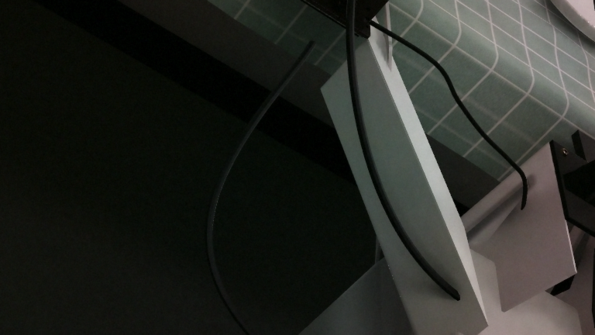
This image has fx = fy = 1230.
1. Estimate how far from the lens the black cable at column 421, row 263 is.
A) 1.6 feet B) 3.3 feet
B) 3.3 feet
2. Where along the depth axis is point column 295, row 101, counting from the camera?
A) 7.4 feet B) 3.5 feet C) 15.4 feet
A) 7.4 feet
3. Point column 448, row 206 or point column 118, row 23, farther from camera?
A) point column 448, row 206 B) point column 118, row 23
B) point column 118, row 23
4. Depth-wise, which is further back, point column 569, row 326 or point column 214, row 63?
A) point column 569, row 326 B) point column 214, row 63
B) point column 214, row 63
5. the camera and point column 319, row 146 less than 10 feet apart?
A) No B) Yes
B) Yes
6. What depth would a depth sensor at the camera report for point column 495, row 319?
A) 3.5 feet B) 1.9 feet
A) 3.5 feet
